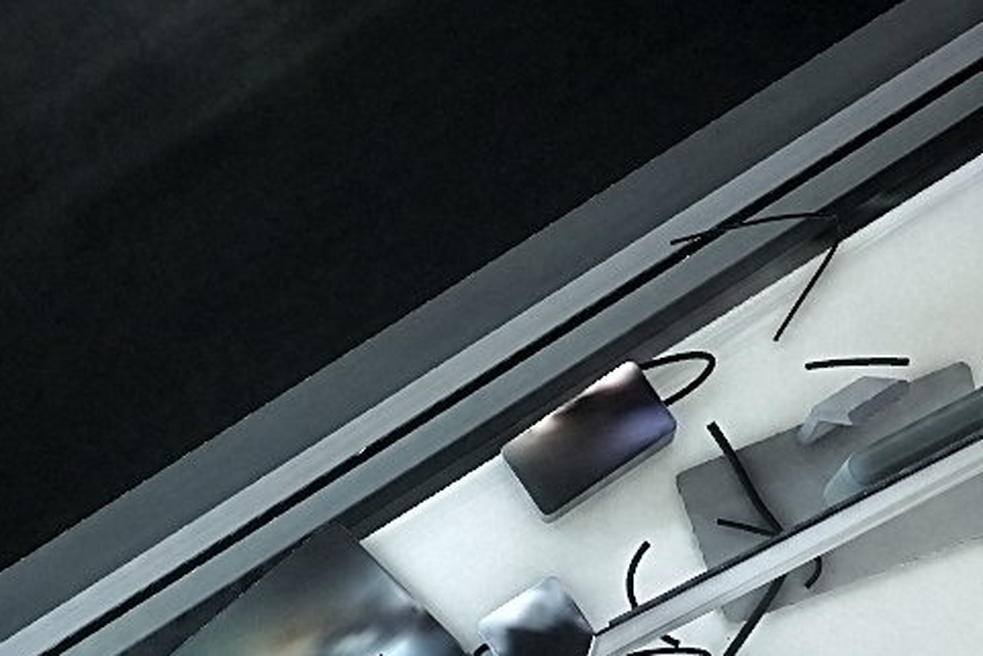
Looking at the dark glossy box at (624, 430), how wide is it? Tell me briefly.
My estimate is 0.08 m.

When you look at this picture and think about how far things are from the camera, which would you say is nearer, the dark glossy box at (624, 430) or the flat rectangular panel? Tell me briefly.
That would be the flat rectangular panel.

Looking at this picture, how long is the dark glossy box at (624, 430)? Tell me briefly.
Roughly 0.13 m at its longest.

